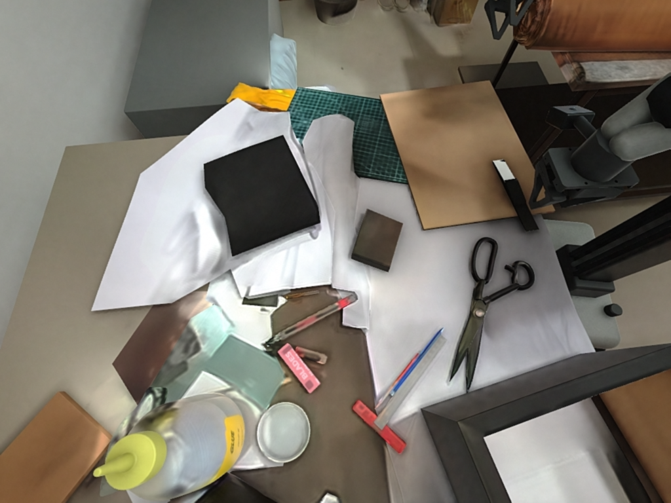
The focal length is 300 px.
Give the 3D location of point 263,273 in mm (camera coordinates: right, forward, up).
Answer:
(-119, 497, -36)

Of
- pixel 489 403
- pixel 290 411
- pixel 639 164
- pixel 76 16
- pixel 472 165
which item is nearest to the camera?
pixel 489 403

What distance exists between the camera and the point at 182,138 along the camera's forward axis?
2.113 feet

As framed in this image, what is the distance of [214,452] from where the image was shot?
1.046 feet

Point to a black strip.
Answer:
[505,173]

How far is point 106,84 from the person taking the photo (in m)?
1.161

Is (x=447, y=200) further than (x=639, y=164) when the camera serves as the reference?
No

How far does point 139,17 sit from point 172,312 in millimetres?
1705

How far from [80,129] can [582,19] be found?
144.1cm

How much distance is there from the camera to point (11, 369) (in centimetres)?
46.3

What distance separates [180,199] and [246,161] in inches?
5.60

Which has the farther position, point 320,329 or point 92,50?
point 92,50

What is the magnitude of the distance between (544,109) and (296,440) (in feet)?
5.651

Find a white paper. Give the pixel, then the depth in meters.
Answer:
(335, 172), 0.564 meters

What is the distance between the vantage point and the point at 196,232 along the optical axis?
524 mm

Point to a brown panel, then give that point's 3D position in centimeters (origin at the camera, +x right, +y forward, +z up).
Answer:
(431, 122), at (20.5, 63.8, 27.5)

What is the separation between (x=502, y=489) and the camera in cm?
26.9

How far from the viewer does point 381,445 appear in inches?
16.37

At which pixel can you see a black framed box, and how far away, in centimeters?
(626, 409), 39.9 centimeters

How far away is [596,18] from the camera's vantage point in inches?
25.13

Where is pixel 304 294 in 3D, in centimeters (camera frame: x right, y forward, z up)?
(-5.2, 49.8, -7.1)
